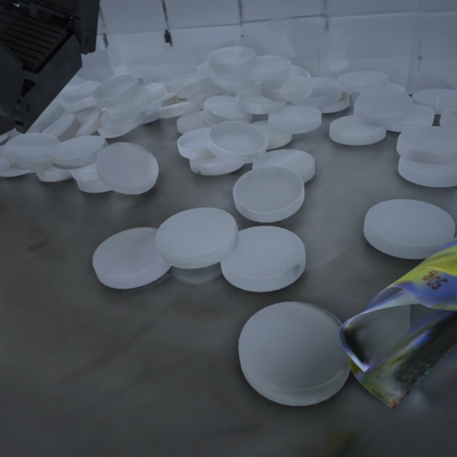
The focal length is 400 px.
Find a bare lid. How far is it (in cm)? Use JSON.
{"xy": [279, 366], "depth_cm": 17.5}
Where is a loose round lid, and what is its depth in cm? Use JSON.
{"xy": [393, 109], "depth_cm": 36.8}
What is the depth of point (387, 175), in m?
0.318
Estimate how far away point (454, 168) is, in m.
0.294
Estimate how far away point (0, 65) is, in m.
0.137
